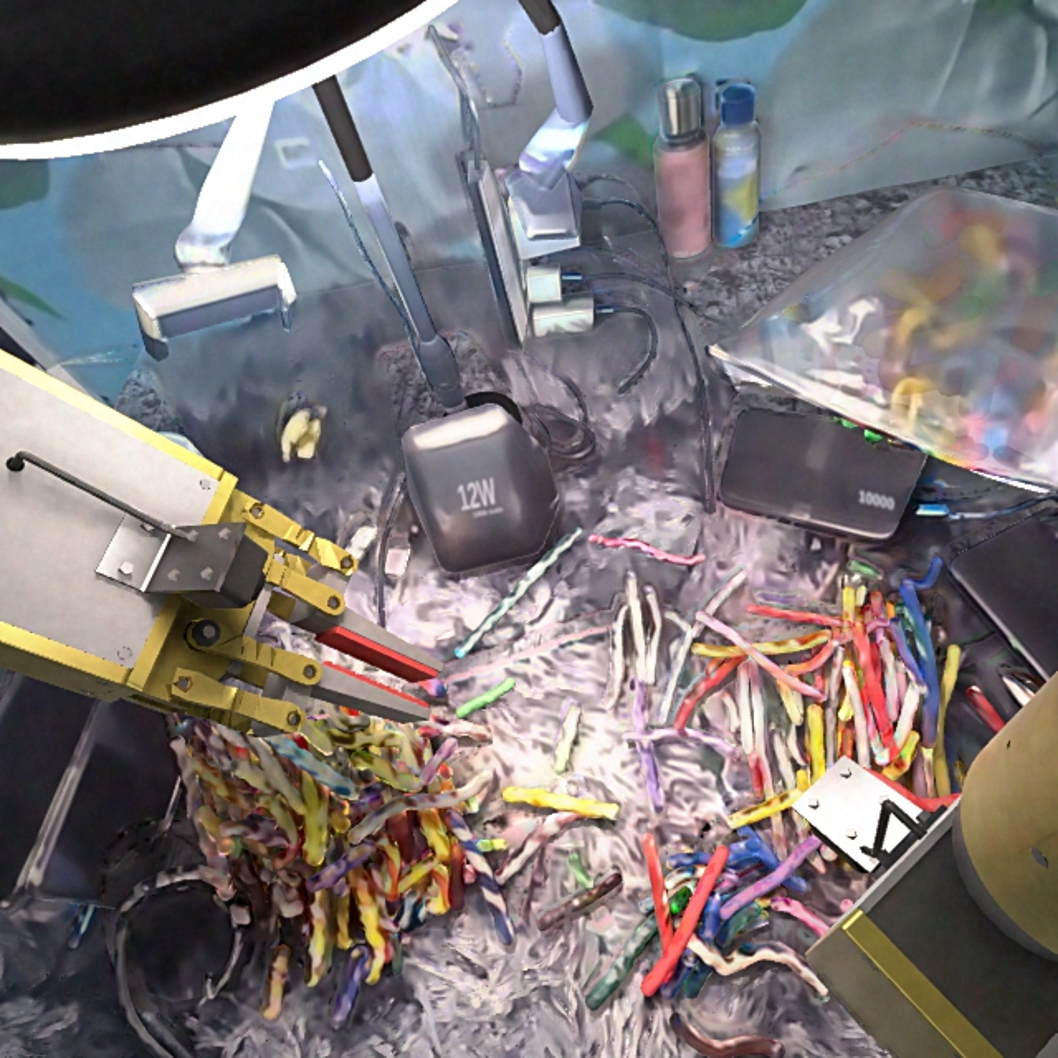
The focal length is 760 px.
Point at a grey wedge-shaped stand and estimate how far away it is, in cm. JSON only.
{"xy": [543, 283], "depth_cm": 58.2}
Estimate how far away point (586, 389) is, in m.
0.58
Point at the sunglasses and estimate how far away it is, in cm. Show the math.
Position in the image: (172, 954)
Edges: (117, 921), (218, 994)
Size in pixels = sqrt((218 - 117)^2 + (994 - 921)^2) = 125 px
Real size ≈ 6.6 cm
Distance = focal length * real size / size in pixels = 760 * 6.6 / 125 = 40.1 cm
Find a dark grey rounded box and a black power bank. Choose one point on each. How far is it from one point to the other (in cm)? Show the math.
Dark grey rounded box: pixel (498, 506), depth ≈ 48.7 cm
Black power bank: pixel (812, 491), depth ≈ 46.8 cm
Difference in the image plane ≈ 19.4 cm
Depth difference = 48.7 - 46.8 = 1.9 cm
Distance = sqrt(difference in the image plane^2 + depth difference^2) = sqrt(19.4^2 + 1.9^2) = 19.5 cm
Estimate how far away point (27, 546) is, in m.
0.25
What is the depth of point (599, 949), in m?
0.38
